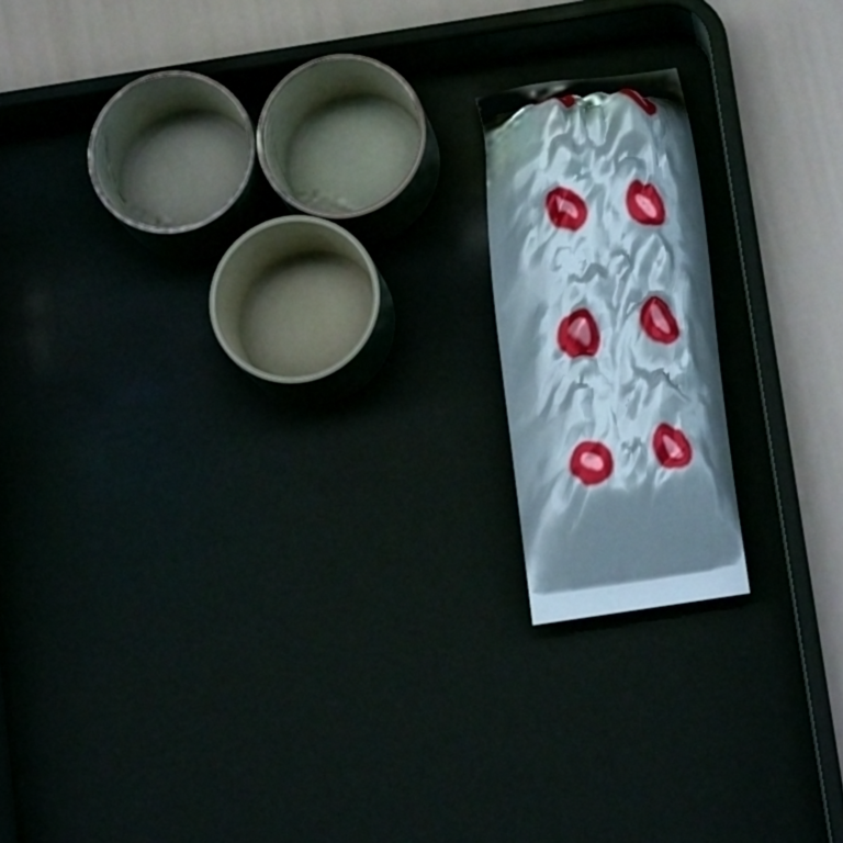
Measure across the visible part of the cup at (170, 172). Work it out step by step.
Actual size ~ 5.6 cm
Edges: (116, 218), (245, 110)
Size in the image = sqrt((245 - 116)**2 + (218 - 110)**2) = 168 px
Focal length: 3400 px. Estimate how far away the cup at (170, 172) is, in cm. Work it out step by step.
Depth = focal length * actual size / size in the image = 3400 * 5.6 / 168 = 113.3 cm
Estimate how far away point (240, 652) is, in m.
1.128
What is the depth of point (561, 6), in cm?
113.0
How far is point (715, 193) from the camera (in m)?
1.142
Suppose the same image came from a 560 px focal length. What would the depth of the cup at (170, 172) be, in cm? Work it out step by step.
Depth = focal length * actual size / size in the image = 560 * 5.6 / 168 = 18.7 cm
